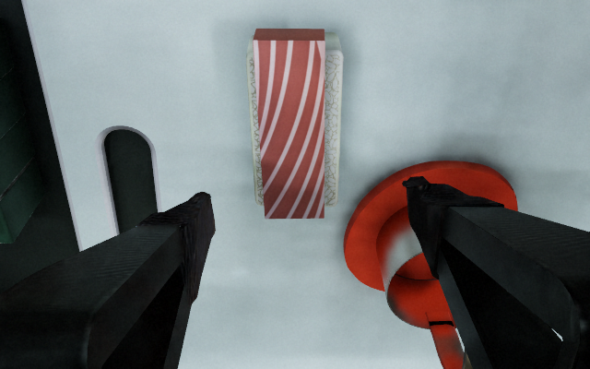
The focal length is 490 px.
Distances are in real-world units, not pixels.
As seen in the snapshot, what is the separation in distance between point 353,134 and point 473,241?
121mm

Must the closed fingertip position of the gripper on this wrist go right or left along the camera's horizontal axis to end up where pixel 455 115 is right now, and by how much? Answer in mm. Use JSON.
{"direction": "right", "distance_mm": 68}

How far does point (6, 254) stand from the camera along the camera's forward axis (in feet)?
0.889

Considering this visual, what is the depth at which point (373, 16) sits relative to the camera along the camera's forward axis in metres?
0.194

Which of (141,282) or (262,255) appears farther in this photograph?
(262,255)

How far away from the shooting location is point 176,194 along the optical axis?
0.790ft

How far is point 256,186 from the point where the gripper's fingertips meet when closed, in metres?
0.064

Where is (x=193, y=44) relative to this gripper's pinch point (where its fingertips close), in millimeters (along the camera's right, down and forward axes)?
(-45, -60, 50)

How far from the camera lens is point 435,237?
12.8 centimetres

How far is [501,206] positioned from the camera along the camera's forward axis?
11.7 cm

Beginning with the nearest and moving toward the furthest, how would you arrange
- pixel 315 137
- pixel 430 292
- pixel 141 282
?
pixel 141 282 < pixel 315 137 < pixel 430 292

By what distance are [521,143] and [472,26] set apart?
0.207 feet

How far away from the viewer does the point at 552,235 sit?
0.096 meters

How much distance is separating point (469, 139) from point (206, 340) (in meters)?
0.194

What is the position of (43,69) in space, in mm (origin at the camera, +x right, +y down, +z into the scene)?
(-104, -48, 204)

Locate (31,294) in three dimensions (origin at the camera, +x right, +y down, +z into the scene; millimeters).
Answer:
(-44, 18, 82)

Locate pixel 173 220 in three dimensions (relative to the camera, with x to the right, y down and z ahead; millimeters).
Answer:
(-30, 9, 123)

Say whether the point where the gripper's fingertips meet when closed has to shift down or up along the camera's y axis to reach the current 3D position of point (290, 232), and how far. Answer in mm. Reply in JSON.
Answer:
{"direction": "down", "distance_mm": 21}

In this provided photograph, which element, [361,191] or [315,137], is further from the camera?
[361,191]

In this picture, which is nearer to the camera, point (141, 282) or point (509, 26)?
point (141, 282)

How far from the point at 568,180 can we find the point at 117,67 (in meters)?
0.214

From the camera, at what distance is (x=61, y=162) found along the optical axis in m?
0.230

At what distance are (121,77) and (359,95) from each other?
0.331 feet

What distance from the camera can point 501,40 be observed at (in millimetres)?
200

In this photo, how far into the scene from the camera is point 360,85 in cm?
21.0

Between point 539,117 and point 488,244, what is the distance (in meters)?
0.144

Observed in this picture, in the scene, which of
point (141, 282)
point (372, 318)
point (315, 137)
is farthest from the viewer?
point (372, 318)
